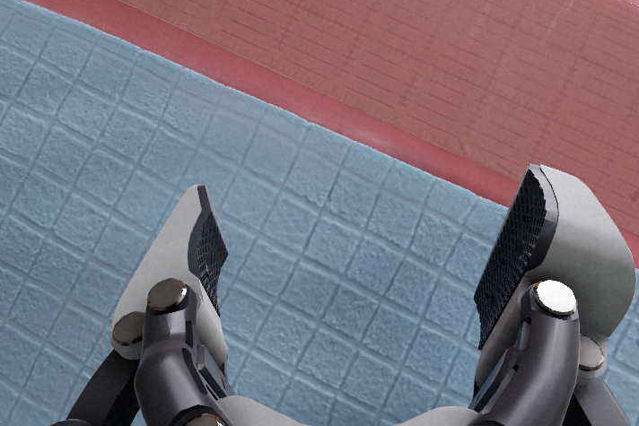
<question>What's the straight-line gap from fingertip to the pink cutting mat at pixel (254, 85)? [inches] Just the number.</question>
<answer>7.4</answer>
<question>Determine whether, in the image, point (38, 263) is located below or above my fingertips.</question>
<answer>below</answer>
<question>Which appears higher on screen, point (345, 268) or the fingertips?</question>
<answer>the fingertips</answer>
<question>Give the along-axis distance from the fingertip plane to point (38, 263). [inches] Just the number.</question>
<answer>2.0</answer>
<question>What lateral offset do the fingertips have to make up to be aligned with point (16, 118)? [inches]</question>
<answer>9.9 left</answer>
